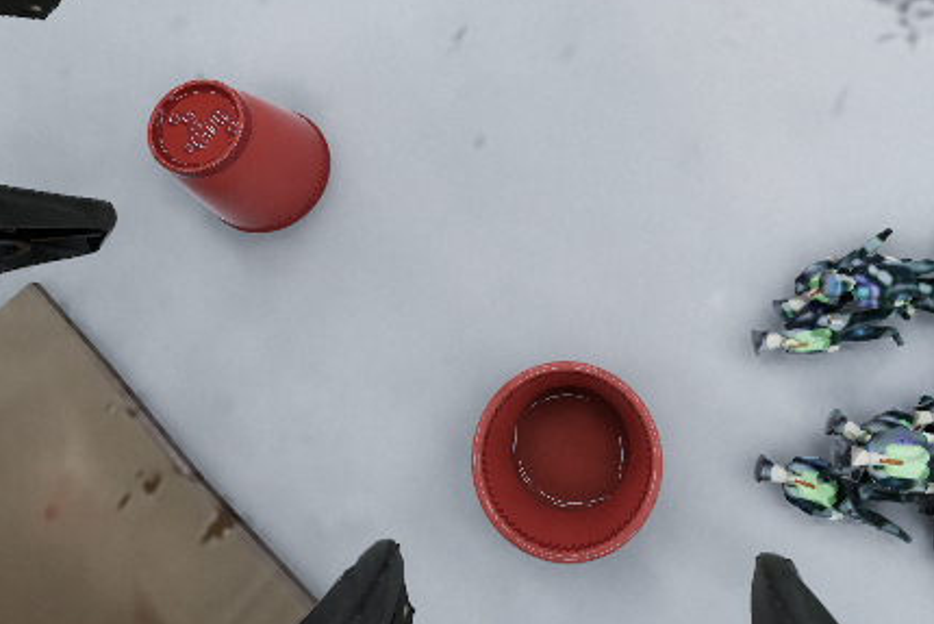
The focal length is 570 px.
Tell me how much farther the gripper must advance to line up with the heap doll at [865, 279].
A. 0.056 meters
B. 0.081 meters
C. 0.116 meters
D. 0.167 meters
A
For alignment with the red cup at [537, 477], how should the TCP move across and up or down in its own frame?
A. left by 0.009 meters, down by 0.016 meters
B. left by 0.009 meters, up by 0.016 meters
A
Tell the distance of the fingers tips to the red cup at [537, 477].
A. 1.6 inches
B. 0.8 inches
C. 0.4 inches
A
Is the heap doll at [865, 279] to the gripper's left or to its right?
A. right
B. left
A
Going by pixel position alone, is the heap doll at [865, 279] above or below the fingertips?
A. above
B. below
A
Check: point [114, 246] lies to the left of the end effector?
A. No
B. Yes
B
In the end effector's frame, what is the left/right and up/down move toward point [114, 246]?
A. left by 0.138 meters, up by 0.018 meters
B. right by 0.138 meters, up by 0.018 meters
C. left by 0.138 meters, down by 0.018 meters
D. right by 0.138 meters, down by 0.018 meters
A
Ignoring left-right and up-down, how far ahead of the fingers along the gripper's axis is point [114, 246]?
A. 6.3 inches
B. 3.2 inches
B
